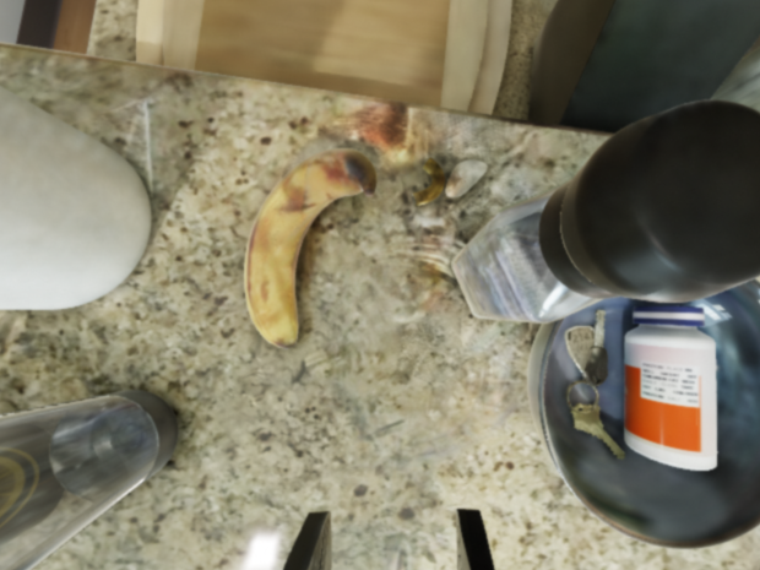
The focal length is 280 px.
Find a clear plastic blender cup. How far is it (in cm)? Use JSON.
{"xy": [37, 506], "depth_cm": 12.7}
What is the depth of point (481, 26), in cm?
33.9
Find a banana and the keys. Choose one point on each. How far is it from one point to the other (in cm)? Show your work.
Banana: pixel (348, 168), depth ≈ 19.7 cm
Keys: pixel (595, 367), depth ≈ 22.3 cm
Difference across the image ≈ 23.9 cm
Depth difference = 22.3 - 19.7 = 2.6 cm
Straight-line distance = √(difference across the image² + depth difference²) = √(23.9² + 2.6²) = 24.0 cm
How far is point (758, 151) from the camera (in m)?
0.066
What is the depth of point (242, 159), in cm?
23.4
